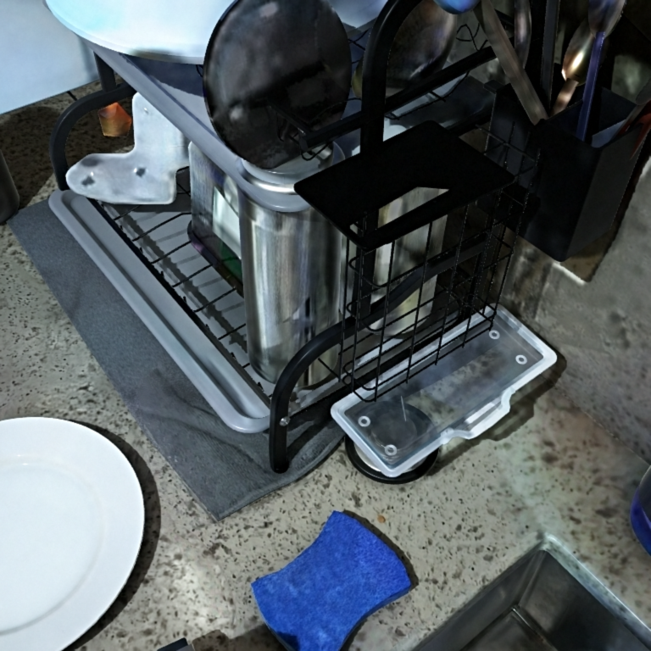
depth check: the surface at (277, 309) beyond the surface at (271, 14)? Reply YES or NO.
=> YES.
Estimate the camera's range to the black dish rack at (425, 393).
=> Roughly 65.3 cm.
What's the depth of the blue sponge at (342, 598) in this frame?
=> Roughly 58.4 cm.
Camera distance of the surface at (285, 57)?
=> Roughly 47.3 cm.
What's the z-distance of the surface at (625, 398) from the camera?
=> Roughly 66.9 cm.
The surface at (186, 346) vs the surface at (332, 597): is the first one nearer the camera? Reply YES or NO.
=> NO.
